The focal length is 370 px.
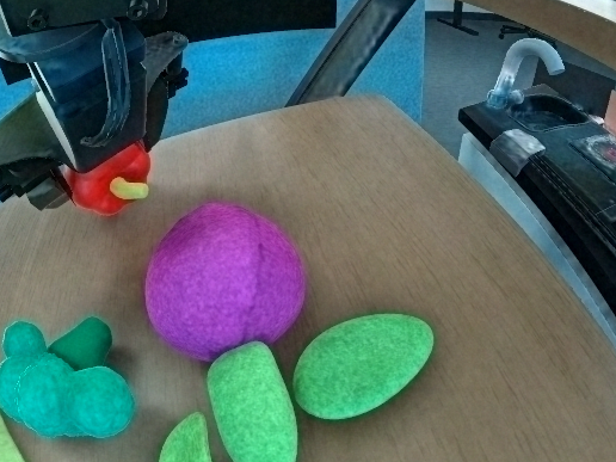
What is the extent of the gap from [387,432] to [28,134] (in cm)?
16.1

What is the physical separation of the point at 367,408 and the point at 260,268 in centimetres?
5.0

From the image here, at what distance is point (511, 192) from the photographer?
0.46 m

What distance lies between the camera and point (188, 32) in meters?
0.35

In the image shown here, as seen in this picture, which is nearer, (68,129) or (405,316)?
(68,129)

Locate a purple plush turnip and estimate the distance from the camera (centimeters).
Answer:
(203,309), 9.9 centimeters

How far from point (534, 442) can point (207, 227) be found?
126mm

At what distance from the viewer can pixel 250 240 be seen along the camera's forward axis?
10.7 cm

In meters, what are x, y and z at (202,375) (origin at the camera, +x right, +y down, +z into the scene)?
(-0.038, 0.051, 0.123)

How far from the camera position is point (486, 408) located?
4.04 inches

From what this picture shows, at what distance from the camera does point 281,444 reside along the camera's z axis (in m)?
0.08

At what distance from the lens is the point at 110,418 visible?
8.9 centimetres

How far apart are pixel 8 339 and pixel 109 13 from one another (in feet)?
0.35

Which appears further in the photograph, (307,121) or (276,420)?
(307,121)

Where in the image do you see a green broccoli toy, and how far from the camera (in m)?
(72, 398), 0.087 m

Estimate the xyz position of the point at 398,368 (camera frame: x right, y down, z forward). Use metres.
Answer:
(0.026, 0.039, 0.100)

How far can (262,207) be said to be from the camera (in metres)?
0.19

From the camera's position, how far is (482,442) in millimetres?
95

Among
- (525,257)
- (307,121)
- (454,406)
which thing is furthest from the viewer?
(307,121)
